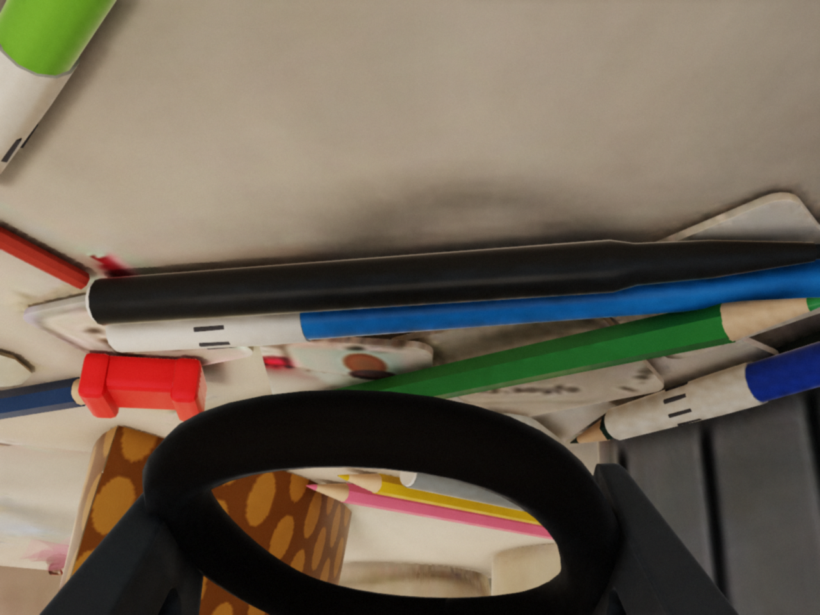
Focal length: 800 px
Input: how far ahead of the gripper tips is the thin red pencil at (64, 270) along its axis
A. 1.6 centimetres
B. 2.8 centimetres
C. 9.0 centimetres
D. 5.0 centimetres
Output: D. 5.0 centimetres
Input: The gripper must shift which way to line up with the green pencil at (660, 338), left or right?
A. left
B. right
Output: B. right
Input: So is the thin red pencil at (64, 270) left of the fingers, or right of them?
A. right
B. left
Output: B. left
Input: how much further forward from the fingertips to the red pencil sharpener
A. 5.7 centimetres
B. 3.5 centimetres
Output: A. 5.7 centimetres
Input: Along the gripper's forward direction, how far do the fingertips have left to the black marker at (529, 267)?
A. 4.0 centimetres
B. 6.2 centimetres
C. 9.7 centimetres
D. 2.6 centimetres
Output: A. 4.0 centimetres
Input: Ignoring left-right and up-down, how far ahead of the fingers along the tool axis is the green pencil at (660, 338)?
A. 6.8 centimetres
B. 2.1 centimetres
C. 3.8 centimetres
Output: C. 3.8 centimetres
